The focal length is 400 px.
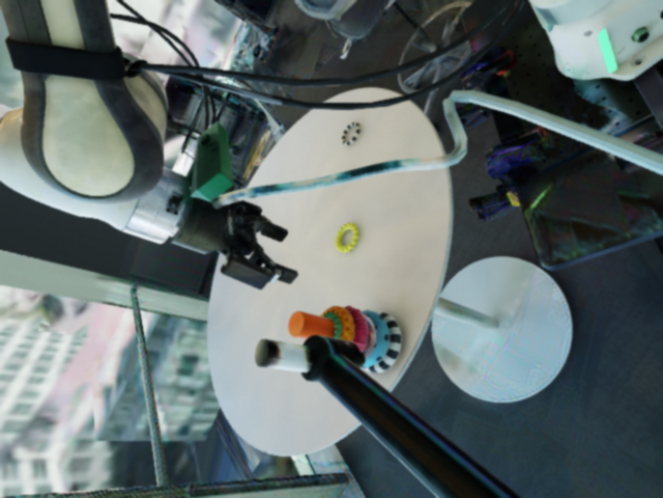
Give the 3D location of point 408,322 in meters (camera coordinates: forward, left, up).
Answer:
(0.686, -0.133, -0.125)

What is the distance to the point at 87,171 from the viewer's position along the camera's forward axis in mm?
307

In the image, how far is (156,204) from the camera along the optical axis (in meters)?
0.440

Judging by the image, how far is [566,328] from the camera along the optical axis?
4.757ft

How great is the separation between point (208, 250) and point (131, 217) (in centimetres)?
9.8

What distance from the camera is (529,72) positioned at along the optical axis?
69.7 cm

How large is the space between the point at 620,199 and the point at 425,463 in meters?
0.535

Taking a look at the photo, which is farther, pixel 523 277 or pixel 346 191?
pixel 523 277

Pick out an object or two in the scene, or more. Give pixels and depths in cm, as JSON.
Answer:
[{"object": "blue ring", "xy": [378, 322], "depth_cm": 67.1}, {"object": "orange ring", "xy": [347, 327], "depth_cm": 62.0}]

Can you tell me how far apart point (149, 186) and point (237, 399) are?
2.633 feet

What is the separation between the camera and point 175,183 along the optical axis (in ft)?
1.499

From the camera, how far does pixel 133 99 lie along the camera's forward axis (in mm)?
314

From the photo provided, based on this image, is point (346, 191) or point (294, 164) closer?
point (346, 191)

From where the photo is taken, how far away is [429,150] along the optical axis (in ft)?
2.527

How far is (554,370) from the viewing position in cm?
143.7

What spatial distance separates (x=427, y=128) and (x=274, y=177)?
57.6 centimetres

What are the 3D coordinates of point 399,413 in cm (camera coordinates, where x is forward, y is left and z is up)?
(20.1, -3.4, -8.3)

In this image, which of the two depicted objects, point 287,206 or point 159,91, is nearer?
point 159,91
